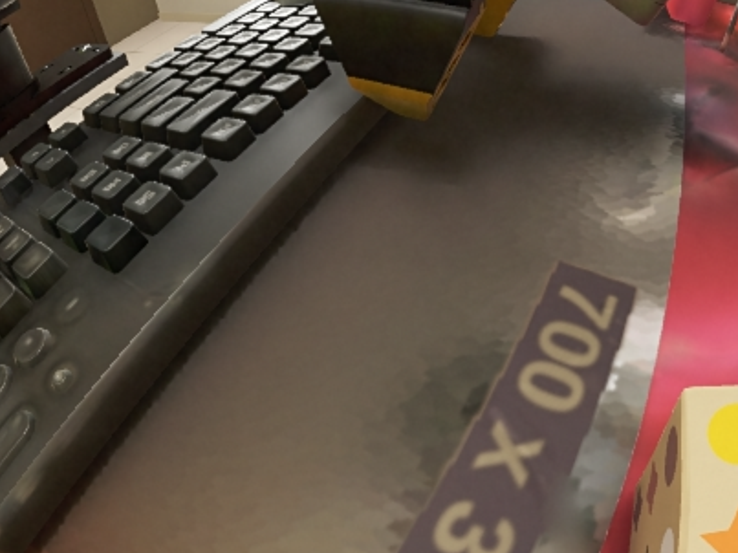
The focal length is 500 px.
Query: Between pixel x=319, y=270 and pixel x=50, y=438, which is nearer the lens?
Result: pixel x=50, y=438
Query: Between pixel x=579, y=400 and pixel x=585, y=75, which is nearer the lens?
Result: pixel x=579, y=400
Query: Between pixel x=57, y=162 and pixel x=669, y=467, which is nearer the lens?
Result: pixel x=669, y=467
Query: Are the camera and pixel x=678, y=83 separated by more than 40 cm?
Result: no
